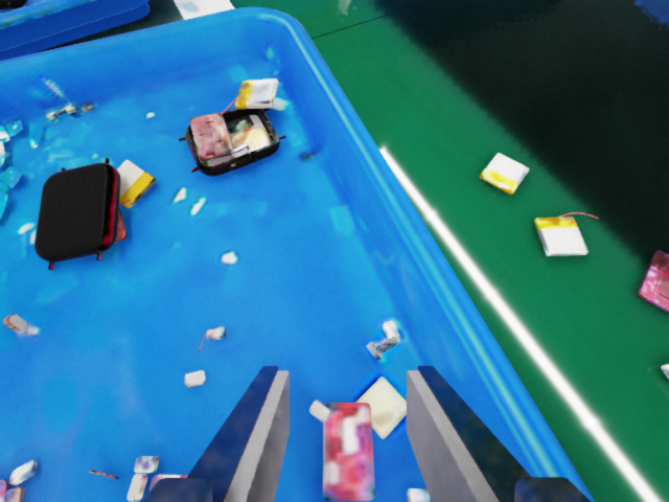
does the open gadget case at <224, 131> sit closer to the lens than the red board at <352, 434> does No
what's the real distance the surface at <164, 472> to the open gadget case at <224, 131> roughly 6 inches
What's the as-the-crow-flies distance from the battery at <554, 230> to the red board at <352, 434>? ~5 inches
